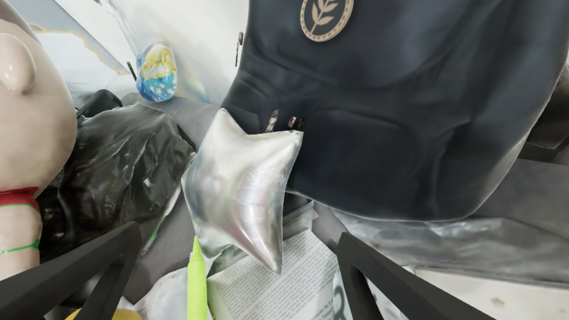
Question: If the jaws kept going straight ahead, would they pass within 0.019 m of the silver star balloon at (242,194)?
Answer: No.

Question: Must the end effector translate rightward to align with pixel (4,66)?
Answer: No.

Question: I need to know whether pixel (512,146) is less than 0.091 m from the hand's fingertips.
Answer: No.

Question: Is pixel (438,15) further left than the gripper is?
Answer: No.

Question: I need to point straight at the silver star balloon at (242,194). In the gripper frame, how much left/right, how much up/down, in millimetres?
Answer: Left by 5 mm, then down by 41 mm.

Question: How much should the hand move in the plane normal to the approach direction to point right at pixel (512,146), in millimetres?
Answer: Right by 176 mm, then up by 28 mm.

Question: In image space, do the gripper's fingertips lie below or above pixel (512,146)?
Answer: Below.

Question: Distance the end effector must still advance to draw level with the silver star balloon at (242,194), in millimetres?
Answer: 96 mm.

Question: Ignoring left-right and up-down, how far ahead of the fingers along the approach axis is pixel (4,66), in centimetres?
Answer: 19.0 cm.

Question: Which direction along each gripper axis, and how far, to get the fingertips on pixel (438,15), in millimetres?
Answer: Right by 139 mm, then up by 106 mm, then forward by 104 mm.

